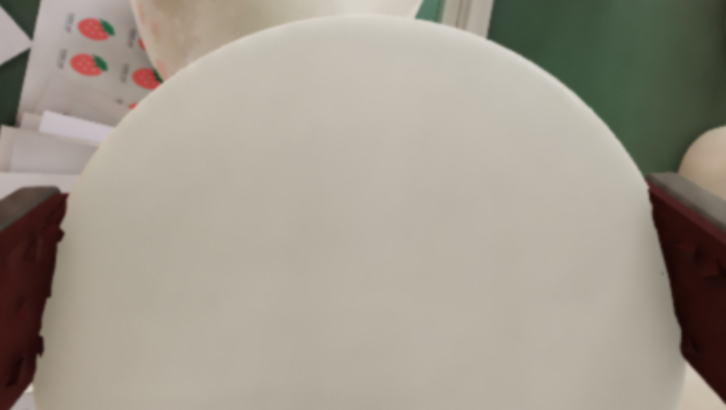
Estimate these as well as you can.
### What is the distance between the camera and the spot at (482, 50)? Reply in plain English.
The depth is 0.072 m.

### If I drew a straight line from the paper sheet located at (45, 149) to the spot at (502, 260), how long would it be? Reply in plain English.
Approximately 0.300 m.

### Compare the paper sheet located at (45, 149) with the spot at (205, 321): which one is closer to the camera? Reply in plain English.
The spot at (205, 321) is closer to the camera.

